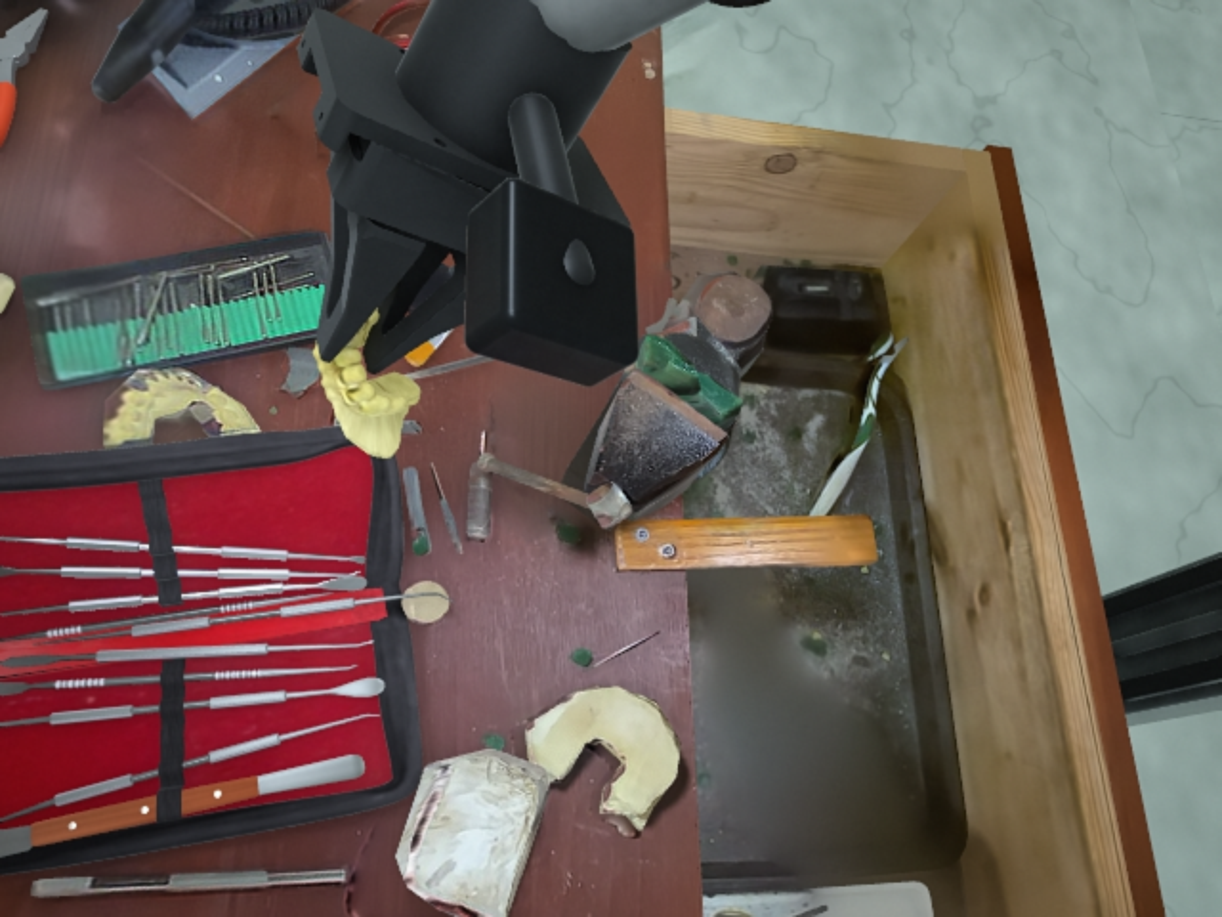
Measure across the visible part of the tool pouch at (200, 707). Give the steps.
True span ≈ 9.4 cm
Edge pixels: (192, 630), (215, 840)
Apparent span = √((215 − 192)² + (840 − 630)²) = 211 px
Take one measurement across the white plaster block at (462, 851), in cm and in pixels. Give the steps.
True span ≈ 6.9 cm
Edge pixels: (443, 911), (496, 751)
Apparent span = √((496 − 443)² + (911 − 751)²) = 169 px
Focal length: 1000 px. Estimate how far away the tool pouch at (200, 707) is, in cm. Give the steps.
Depth = focal length × true span ÷ apparent span = 1000 × 9.4 ÷ 211 = 44.5 cm
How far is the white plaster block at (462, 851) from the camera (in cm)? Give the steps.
Depth = focal length × true span ÷ apparent span = 1000 × 6.9 ÷ 169 = 40.8 cm
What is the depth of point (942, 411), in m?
0.73
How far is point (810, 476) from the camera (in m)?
0.75
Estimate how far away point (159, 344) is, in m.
0.51
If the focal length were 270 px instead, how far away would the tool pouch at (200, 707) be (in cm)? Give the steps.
Depth = focal length × true span ÷ apparent span = 270 × 9.4 ÷ 211 = 12.0 cm
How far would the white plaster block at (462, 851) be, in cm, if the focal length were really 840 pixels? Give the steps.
Depth = focal length × true span ÷ apparent span = 840 × 6.9 ÷ 169 = 34.3 cm
